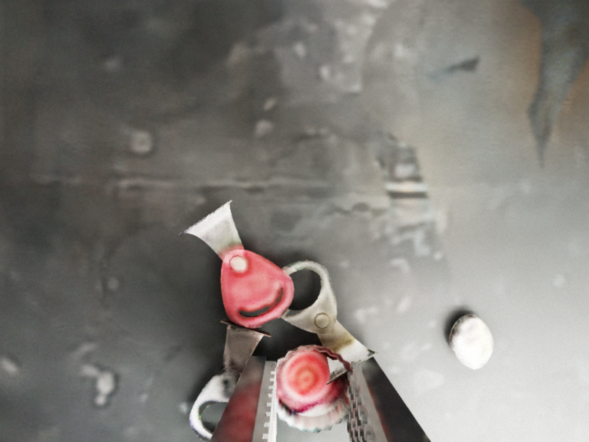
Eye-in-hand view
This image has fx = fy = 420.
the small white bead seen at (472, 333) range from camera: 11.9 centimeters.
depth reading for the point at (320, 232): 12.1 centimeters.
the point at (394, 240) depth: 12.1 centimeters.
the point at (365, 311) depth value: 12.3 centimeters.
